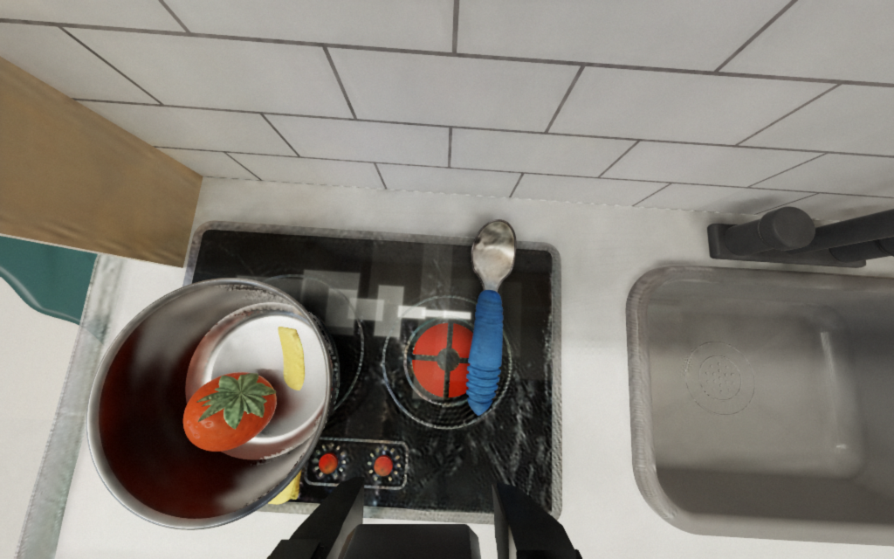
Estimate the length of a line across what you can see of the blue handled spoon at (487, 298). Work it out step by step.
True size ≈ 13.2 cm
Edges: (473, 410), (497, 219)
Apparent size = √((497 - 473)² + (410 - 219)²) = 193 px
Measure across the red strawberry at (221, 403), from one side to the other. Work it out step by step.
True size ≈ 4.0 cm
Edges: (203, 385), (254, 436)
Apparent size = √((254 - 203)² + (436 - 385)²) = 72 px
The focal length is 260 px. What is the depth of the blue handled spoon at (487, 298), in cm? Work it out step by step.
Distance = focal length × true size / apparent size = 260 × 13.2 / 193 = 17.8 cm
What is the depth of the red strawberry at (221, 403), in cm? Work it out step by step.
Distance = focal length × true size / apparent size = 260 × 4.0 / 72 = 14.4 cm
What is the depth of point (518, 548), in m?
0.07
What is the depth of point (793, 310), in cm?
24.9
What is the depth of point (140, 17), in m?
0.09
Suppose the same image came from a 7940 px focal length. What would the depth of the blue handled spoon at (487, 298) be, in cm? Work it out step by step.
Distance = focal length × true size / apparent size = 7940 × 13.2 / 193 = 543.0 cm
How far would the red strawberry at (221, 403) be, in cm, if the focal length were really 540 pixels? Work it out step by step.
Distance = focal length × true size / apparent size = 540 × 4.0 / 72 = 30.0 cm
